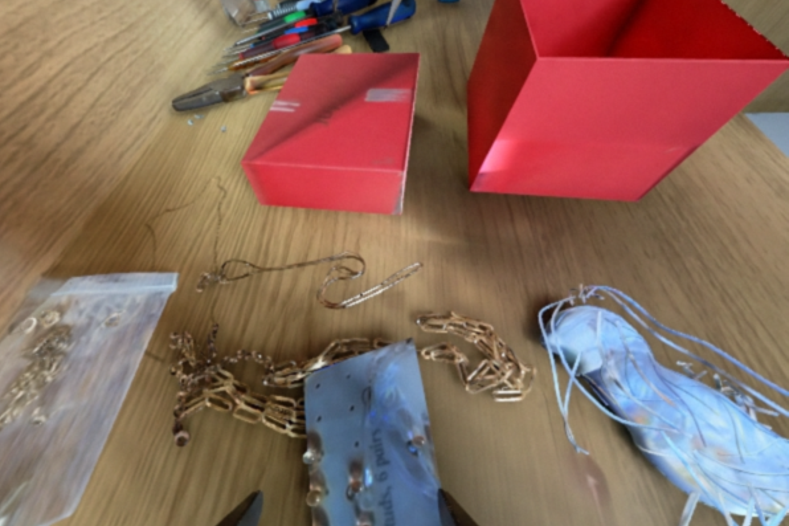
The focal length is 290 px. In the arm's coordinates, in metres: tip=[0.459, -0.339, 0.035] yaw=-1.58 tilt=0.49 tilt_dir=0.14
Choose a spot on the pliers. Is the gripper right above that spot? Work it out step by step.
Pliers: at (237, 88)
Going straight down, the gripper lands at: (354, 490)
Error right in the picture ≈ -0.113 m
Error up in the picture ≈ 0.284 m
Picture right, in the arm's axes = (cos(yaw), sin(yaw)) = (cos(-1.58), sin(-1.58)) = (-0.009, -1.000)
Picture up, in the arm's axes = (-sin(yaw), cos(yaw)) = (1.000, -0.009)
Move = error right * picture right + error up * picture up = -0.113 * (-0.009, -1.000) + 0.284 * (1.000, -0.009) = (0.285, 0.110) m
Goal = tip + move = (0.459, -0.339) + (0.285, 0.110) = (0.744, -0.229) m
Length of the move = sqrt(0.285^2 + 0.110^2) = 0.305 m
Lined up (within 0.02 m)? 0.305 >= 0.02, so no
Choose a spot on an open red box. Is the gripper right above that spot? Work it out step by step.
Open red box: at (605, 68)
Going straight down, the gripper lands at: (354, 490)
Error right in the picture ≈ 0.109 m
Error up in the picture ≈ 0.144 m
Picture right, in the arm's axes = (cos(yaw), sin(yaw)) = (cos(-1.58), sin(-1.58)) = (-0.009, -1.000)
Picture up, in the arm's axes = (-sin(yaw), cos(yaw)) = (1.000, -0.009)
Move = error right * picture right + error up * picture up = 0.109 * (-0.009, -1.000) + 0.144 * (1.000, -0.009) = (0.143, -0.110) m
Goal = tip + move = (0.459, -0.339) + (0.143, -0.110) = (0.602, -0.449) m
Length of the move = sqrt(0.143^2 + (-0.110)^2) = 0.180 m
Lined up (within 0.02 m)? 0.180 >= 0.02, so no
